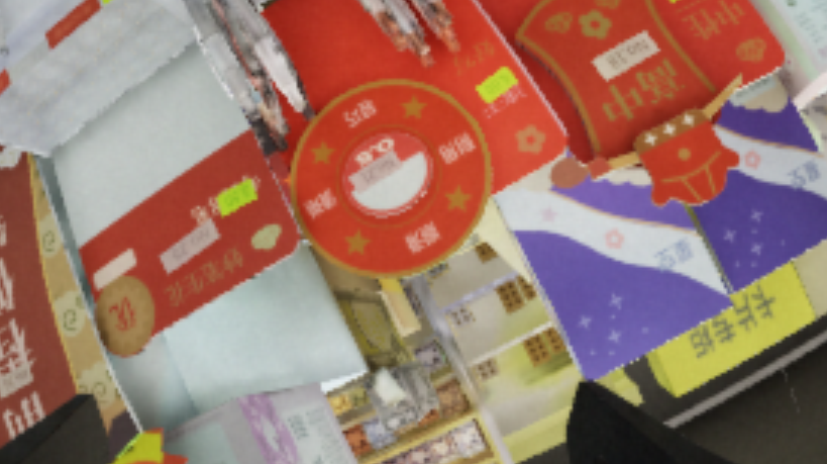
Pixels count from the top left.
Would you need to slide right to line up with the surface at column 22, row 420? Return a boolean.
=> false
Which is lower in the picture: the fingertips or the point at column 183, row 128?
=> the fingertips
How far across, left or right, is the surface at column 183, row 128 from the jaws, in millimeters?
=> left 89 millimeters
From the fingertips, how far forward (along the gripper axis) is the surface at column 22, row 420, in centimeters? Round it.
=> approx. 21 centimeters
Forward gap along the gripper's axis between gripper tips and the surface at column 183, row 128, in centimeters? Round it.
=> approx. 29 centimeters
